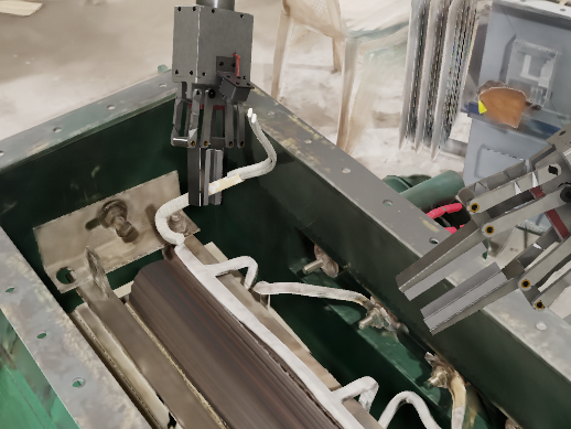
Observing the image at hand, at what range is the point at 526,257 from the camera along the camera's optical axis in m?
0.560

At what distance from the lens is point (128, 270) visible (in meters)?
1.110

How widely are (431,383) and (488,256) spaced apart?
1232 millimetres

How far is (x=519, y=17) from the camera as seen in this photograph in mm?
1702

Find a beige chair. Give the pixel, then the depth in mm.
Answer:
(365, 9), 2220 mm

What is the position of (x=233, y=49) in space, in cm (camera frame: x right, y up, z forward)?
(-5.7, 18.1, 92.1)

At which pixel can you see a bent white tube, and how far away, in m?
[234, 175], 0.910 m

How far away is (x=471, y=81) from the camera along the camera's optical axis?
6.141ft

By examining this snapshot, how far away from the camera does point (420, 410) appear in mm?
859

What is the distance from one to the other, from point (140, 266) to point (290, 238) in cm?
23.5

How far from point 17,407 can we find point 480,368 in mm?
467

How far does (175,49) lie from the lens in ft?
2.971

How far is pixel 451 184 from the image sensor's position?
1.223 metres

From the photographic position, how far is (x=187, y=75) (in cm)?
89.6

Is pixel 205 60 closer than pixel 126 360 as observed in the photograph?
Yes

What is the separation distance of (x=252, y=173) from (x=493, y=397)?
339mm

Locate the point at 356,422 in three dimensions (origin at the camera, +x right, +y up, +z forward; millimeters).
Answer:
(68, -199, 794)

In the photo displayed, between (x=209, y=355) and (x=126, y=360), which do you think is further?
(x=126, y=360)

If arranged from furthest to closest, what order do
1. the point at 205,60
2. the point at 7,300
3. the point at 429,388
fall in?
the point at 205,60
the point at 429,388
the point at 7,300
